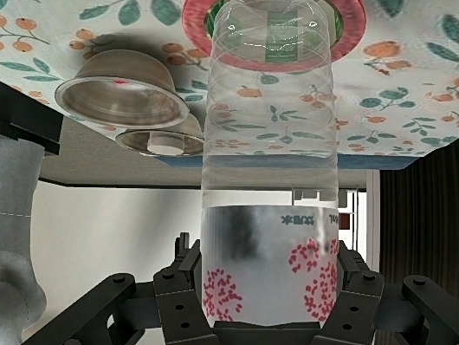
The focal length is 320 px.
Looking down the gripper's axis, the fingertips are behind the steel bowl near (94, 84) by 16.4 cm.
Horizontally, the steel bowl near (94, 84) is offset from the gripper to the left.
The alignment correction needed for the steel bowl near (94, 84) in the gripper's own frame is 18.9 cm left and 11.3 cm up.
